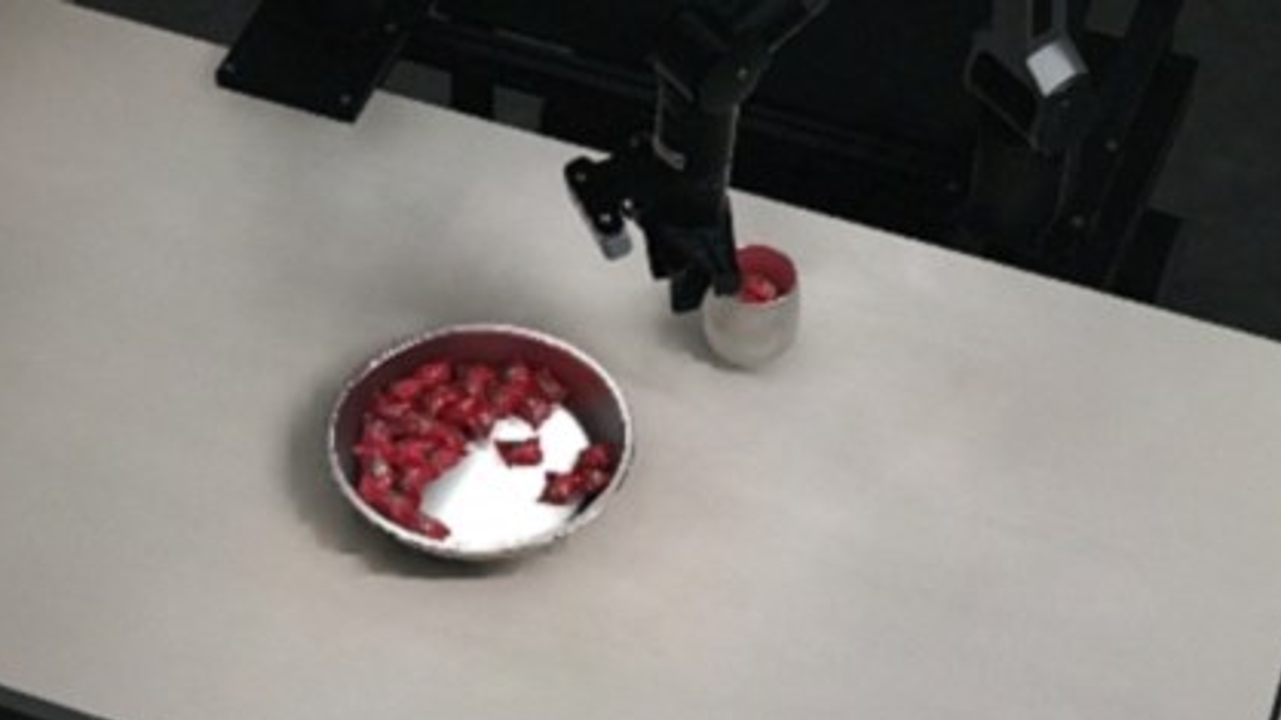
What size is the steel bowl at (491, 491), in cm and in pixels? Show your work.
Real span: about 23.0 cm
Edge pixels: (325, 441), (633, 441)
Span in pixels = 633 - 325 = 308 px
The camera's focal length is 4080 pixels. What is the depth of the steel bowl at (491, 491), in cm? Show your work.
Depth = focal length * real span / span in pixels = 4080 * 23.0 / 308 = 304.7 cm
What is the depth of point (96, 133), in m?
3.323
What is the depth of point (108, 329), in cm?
318.0
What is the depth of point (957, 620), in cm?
298.8
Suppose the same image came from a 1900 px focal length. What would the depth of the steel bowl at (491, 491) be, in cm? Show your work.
Depth = focal length * real span / span in pixels = 1900 * 23.0 / 308 = 141.9 cm
